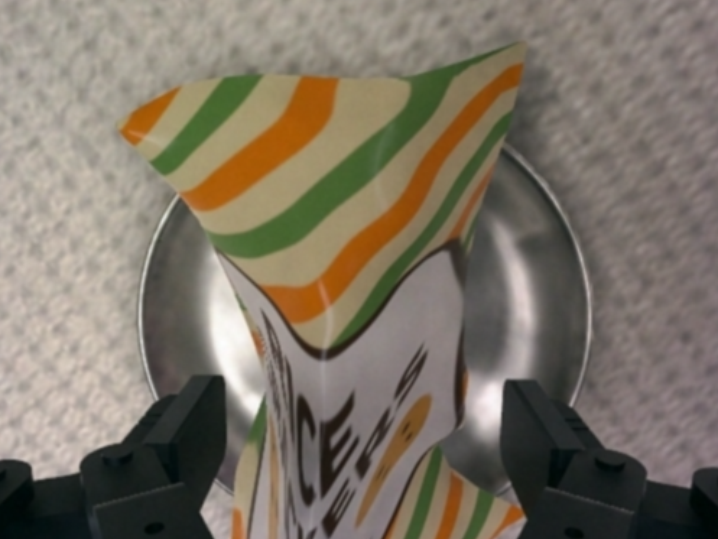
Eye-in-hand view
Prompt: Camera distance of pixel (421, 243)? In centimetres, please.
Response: Approximately 14.2 cm.

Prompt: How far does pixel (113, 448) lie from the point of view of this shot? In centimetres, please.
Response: Somewhere near 10.6 cm.

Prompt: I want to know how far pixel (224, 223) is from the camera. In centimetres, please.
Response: Approximately 14.7 cm.

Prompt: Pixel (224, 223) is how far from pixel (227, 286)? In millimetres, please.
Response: 55 mm or so.

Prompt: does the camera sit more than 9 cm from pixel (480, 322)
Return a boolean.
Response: True

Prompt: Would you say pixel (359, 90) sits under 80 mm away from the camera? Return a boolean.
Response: False

